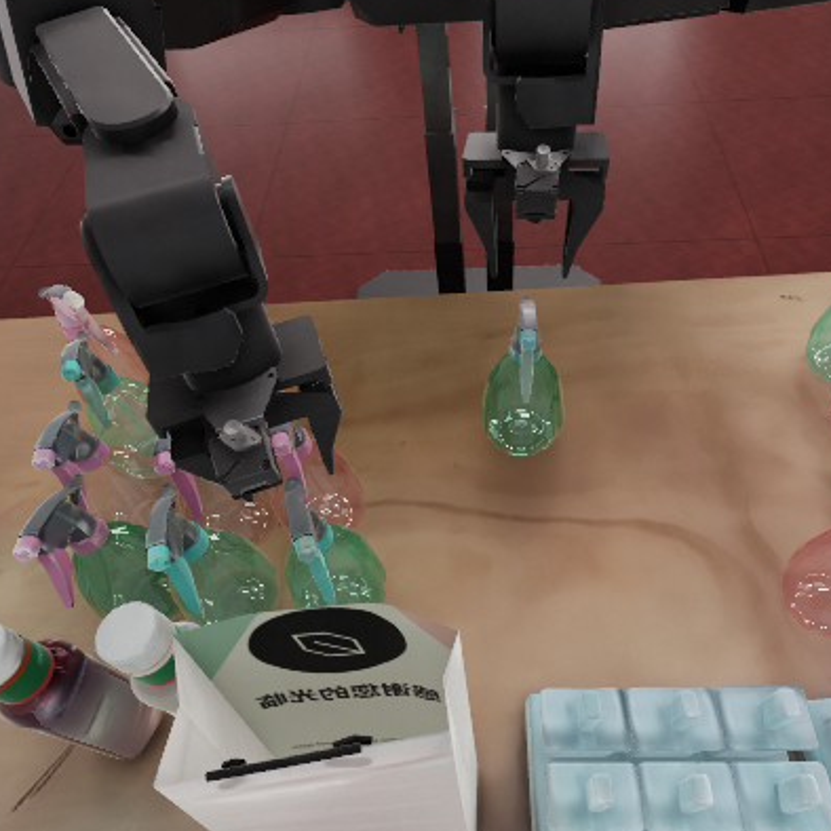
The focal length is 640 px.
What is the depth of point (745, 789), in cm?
43.2
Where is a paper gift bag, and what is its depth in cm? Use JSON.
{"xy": [321, 701], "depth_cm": 45.1}
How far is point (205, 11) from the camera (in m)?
0.59
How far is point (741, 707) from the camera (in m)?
0.46
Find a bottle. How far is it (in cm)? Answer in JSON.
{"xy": [68, 686], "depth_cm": 44.6}
